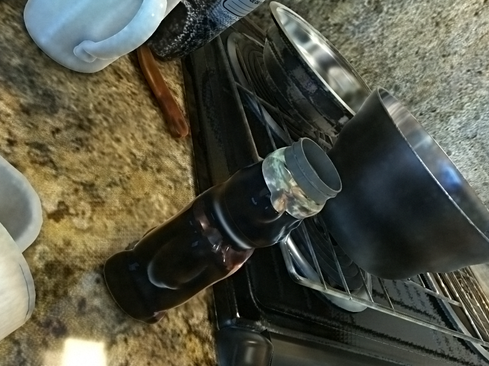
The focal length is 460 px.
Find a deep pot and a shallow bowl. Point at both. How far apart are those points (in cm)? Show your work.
Deep pot: at (399, 211), depth ≈ 38.8 cm
Shallow bowl: at (314, 79), depth ≈ 55.5 cm
Offset across the image ≈ 13.4 cm
Depth offset = 55.5 − 38.8 = 16.7 cm
Straight-line distance = √(offset across the image² + depth offset²) = √(13.4² + 16.7²) = 21.4 cm
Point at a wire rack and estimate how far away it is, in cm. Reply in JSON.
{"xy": [288, 266], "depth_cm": 37.8}
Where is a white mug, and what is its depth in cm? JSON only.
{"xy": [86, 2], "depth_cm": 32.3}
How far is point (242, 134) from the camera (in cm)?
50.8
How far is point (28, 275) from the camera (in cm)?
9.5
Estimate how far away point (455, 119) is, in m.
1.10
